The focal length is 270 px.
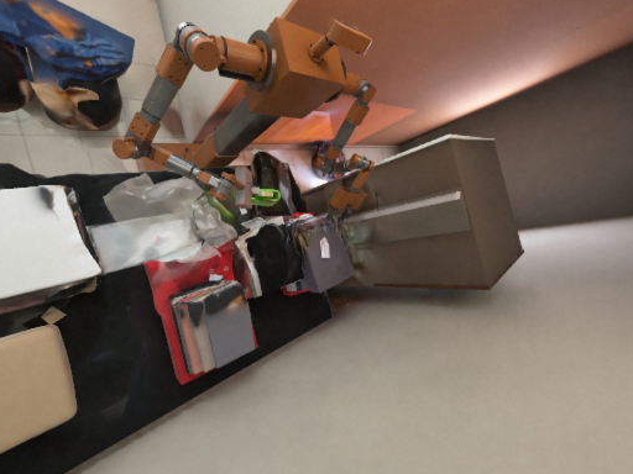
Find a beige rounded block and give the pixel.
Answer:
[29, 386]

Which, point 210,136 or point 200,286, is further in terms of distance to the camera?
point 210,136

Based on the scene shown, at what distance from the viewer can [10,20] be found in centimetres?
119.2

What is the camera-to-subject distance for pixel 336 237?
1.41 meters

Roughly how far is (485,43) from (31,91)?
9.143 ft

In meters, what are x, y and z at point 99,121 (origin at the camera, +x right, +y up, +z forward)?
(-1.338, 0.709, 1.513)

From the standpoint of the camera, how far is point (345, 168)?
1228 mm

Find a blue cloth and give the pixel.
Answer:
[87,48]

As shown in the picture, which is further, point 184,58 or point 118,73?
point 118,73

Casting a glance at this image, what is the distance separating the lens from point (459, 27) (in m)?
1.52

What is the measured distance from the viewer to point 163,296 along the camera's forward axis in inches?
40.08

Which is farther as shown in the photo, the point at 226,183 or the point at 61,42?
the point at 61,42

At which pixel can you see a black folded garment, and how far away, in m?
(263, 248), 1.167 m

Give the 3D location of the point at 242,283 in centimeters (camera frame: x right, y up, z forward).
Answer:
(-36.2, -21.7, 125.4)

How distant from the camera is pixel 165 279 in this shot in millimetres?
1017

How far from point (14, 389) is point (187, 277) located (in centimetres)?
55.2

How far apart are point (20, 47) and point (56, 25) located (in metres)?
0.26

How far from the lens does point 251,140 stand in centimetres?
128.9

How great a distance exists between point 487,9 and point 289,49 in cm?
132.1

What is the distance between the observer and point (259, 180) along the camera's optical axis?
4.488 feet
